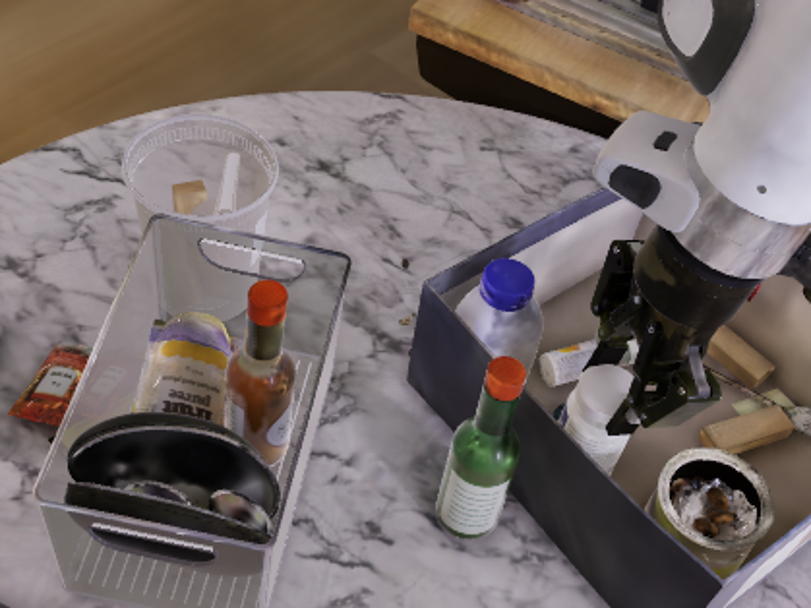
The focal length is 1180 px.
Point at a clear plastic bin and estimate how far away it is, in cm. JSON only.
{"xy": [113, 374], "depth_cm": 83.9}
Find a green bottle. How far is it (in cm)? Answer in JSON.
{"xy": [482, 454], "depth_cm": 80.4}
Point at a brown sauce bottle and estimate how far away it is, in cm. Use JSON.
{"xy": [268, 415], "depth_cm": 83.1}
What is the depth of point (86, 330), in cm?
95.7
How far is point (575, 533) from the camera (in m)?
0.858
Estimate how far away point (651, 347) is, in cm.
76.9
